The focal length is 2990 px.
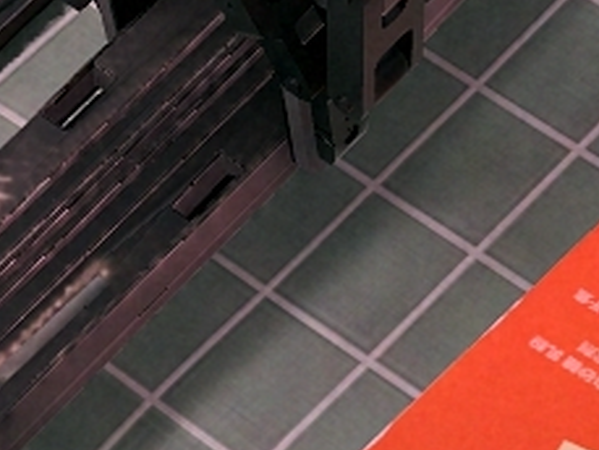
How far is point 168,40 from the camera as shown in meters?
0.834

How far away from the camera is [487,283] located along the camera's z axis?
845 mm

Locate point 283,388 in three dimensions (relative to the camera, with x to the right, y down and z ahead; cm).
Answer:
(-0.4, 4.5, 82.9)

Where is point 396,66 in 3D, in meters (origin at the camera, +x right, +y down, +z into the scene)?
(0.025, -0.041, 0.770)

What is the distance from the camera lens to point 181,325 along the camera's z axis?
84.4 cm

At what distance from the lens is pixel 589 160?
0.867m

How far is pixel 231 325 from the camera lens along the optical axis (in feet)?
2.767

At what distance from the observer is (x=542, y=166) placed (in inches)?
34.14

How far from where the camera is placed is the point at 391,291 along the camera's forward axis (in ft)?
2.776

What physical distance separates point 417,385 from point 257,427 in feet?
0.150

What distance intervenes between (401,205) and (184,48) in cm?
8.1

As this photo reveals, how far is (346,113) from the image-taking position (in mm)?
772

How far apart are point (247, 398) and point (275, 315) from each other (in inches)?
1.14
